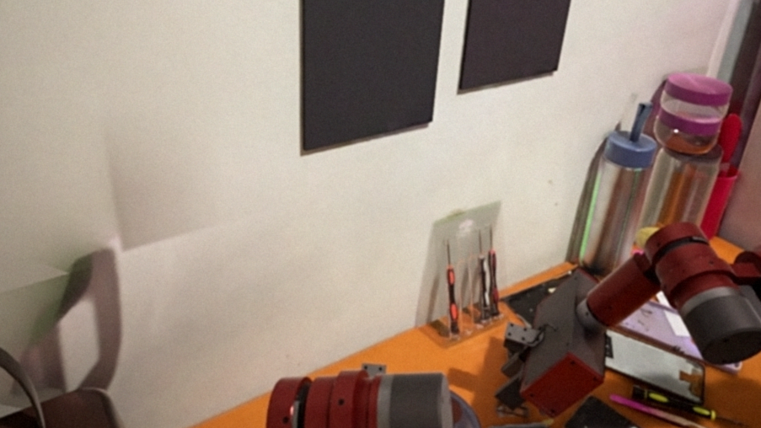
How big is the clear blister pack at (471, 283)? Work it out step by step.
Real size: about 18.5 cm
Endpoints: (467, 210), (475, 333)
Size in pixels = sqrt((475 - 467)^2 + (333 - 210)^2) = 123 px
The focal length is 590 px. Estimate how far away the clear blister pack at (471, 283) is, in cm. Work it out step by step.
Distance = focal length * real size / size in pixels = 590 * 18.5 / 123 = 88.7 cm
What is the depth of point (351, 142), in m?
0.659
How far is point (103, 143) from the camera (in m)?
0.508
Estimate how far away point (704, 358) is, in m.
0.502
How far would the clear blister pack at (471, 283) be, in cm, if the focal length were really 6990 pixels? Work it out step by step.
Distance = focal length * real size / size in pixels = 6990 * 18.5 / 123 = 1051.3 cm
